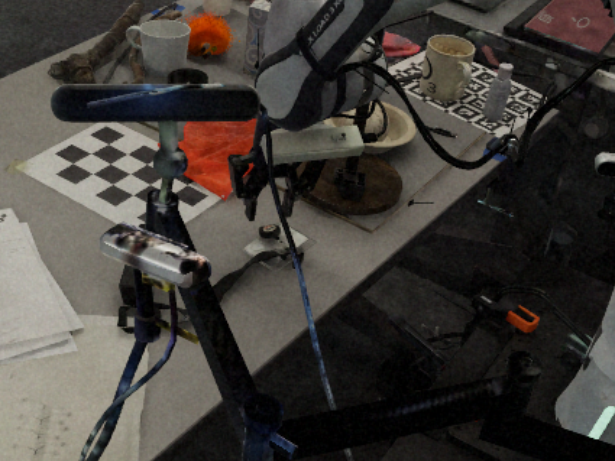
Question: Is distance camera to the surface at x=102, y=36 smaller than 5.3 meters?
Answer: Yes.

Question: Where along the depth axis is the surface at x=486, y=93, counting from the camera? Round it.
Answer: 2.2 meters.

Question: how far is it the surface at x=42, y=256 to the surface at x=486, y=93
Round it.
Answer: 1.0 meters.

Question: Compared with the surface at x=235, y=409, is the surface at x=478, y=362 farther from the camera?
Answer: Yes.

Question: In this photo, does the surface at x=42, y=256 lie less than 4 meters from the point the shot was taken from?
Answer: Yes.

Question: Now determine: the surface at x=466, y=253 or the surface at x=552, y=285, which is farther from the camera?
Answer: The surface at x=466, y=253.

